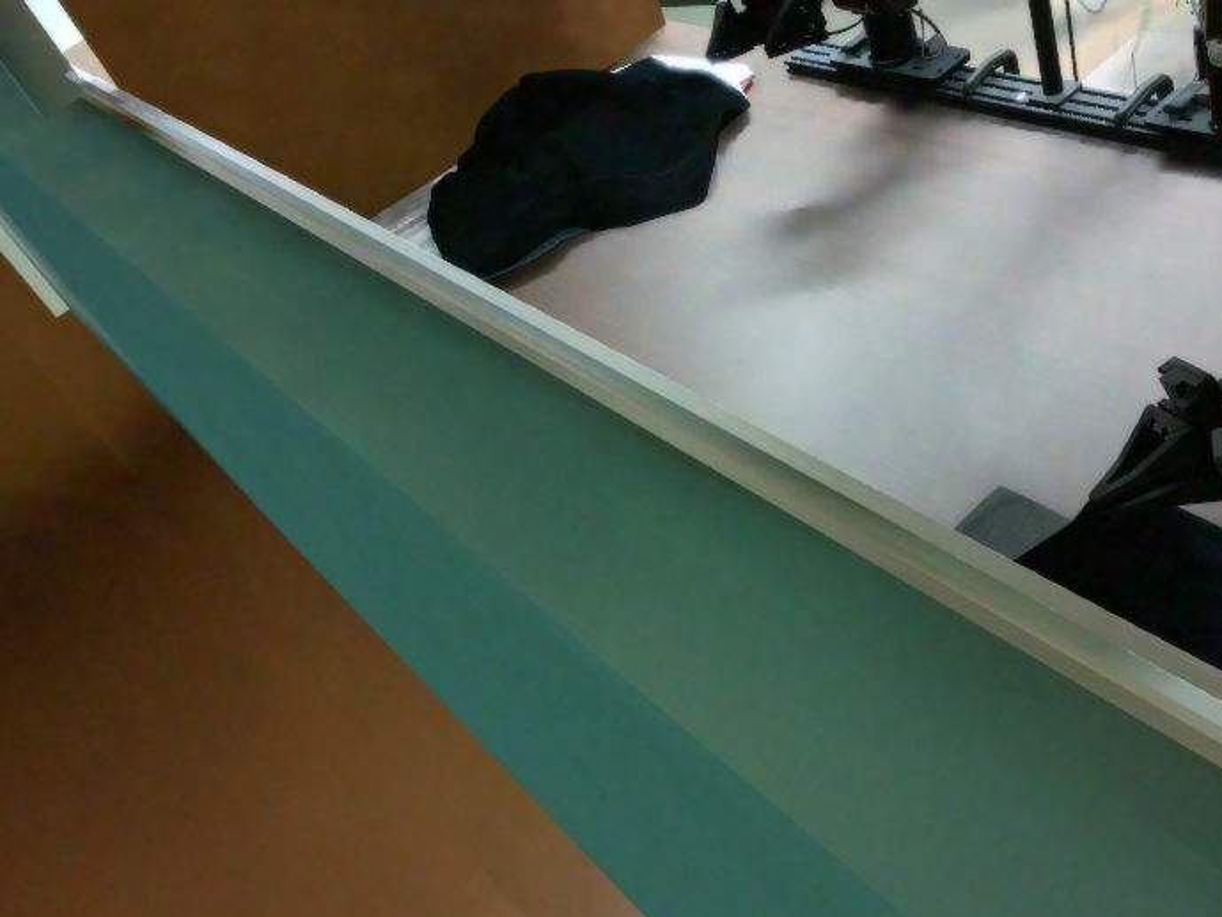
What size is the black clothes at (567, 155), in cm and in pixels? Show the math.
Real span ≈ 45.9 cm
Edges: (429, 204), (742, 94)
Span in pixels = sqrt((742 - 429)^2 + (204 - 94)^2) = 332 px
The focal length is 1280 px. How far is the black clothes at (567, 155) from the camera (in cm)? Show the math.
Depth = focal length * real span / span in pixels = 1280 * 45.9 / 332 = 177.0 cm
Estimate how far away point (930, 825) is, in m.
0.51
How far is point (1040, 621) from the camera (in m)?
0.53
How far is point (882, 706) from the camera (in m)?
0.56
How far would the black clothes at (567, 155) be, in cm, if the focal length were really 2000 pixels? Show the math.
Depth = focal length * real span / span in pixels = 2000 * 45.9 / 332 = 276.5 cm
